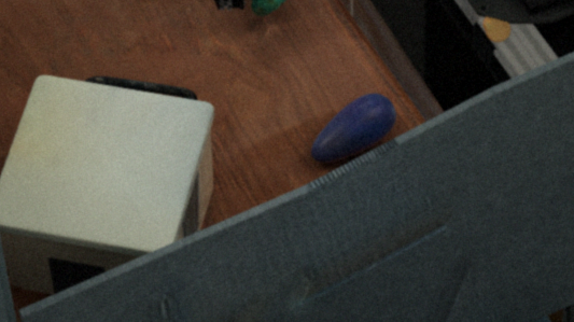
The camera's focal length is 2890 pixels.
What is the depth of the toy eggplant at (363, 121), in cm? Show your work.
Real size ~ 8.0 cm
Edges: (312, 157), (392, 103)
Size in pixels = sqrt((392 - 312)**2 + (157 - 103)**2) = 97 px
Distance = focal length * real size / size in pixels = 2890 * 8.0 / 97 = 238.4 cm
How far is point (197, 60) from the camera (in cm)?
246.1
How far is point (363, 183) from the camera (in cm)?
225.4
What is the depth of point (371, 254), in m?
2.325
